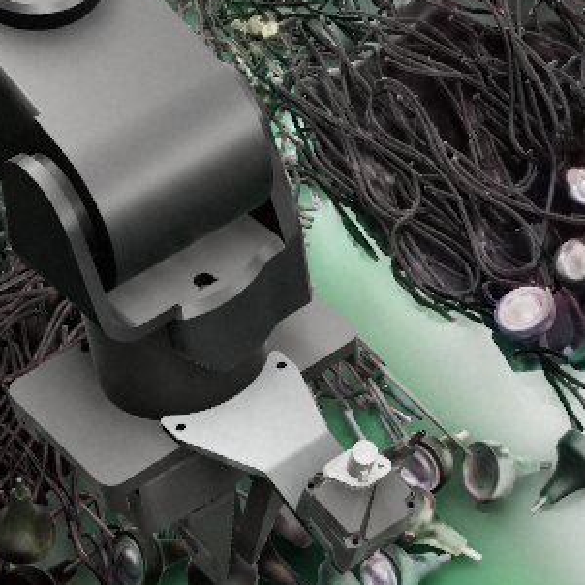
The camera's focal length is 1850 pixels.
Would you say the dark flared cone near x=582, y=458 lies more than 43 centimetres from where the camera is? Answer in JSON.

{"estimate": true}

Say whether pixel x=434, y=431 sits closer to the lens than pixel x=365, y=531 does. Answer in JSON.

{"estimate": false}

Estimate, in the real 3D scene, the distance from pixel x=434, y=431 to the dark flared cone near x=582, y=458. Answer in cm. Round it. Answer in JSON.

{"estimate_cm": 7}

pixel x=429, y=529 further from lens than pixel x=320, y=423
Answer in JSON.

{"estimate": true}

